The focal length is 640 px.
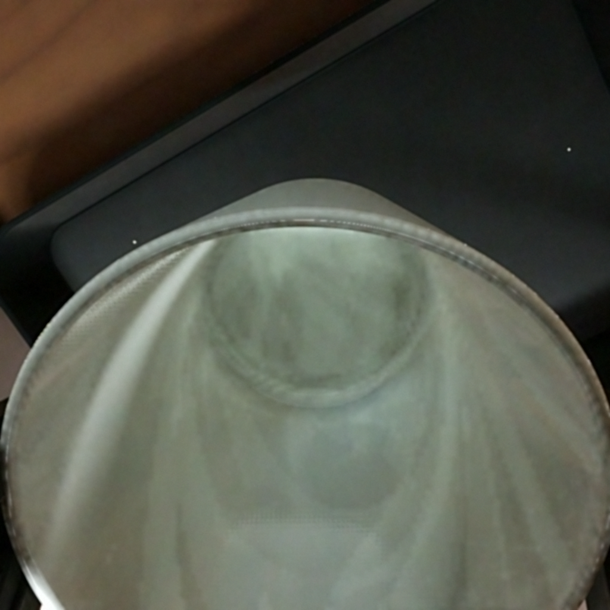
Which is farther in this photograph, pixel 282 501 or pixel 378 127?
pixel 378 127

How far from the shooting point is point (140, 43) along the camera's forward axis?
271mm

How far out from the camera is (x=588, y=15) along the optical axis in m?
0.256

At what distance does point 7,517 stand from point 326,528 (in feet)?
0.206

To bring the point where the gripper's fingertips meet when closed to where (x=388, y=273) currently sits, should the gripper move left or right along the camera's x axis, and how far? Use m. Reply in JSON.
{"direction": "right", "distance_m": 0.019}

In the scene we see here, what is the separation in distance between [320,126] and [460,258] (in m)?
0.221

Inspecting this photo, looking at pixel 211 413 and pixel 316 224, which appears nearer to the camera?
pixel 316 224

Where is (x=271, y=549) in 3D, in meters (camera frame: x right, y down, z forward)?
(-0.006, 0.045, 0.119)

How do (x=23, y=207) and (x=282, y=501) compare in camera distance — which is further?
(x=23, y=207)

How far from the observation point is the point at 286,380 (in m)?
0.162

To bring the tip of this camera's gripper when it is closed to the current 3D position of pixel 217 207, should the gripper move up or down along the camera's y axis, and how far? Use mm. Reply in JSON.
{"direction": "up", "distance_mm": 62}

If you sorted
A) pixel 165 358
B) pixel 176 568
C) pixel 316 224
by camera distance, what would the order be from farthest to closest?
pixel 165 358 → pixel 176 568 → pixel 316 224

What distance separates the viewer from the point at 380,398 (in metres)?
0.155

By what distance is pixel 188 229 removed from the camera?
2.65 inches

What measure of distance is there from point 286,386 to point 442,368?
4.2cm

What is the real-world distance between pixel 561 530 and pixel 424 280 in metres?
0.073

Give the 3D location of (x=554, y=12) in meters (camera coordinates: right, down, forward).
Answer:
(0.101, -0.119, 0.261)

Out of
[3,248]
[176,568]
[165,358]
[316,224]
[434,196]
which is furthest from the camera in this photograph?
[434,196]

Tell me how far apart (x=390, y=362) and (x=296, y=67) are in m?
0.138

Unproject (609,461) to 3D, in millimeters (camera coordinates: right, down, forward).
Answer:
(35, 18, 74)

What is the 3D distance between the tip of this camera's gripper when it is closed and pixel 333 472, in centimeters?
4.4

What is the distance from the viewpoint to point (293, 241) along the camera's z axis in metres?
0.150

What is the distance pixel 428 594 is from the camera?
10.3 centimetres

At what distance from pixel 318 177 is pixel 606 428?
22.2 centimetres

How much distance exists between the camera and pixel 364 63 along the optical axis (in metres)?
0.268

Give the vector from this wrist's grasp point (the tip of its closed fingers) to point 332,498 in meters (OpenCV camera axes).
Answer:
(0.005, 0.021, 0.033)

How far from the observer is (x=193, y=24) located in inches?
10.56
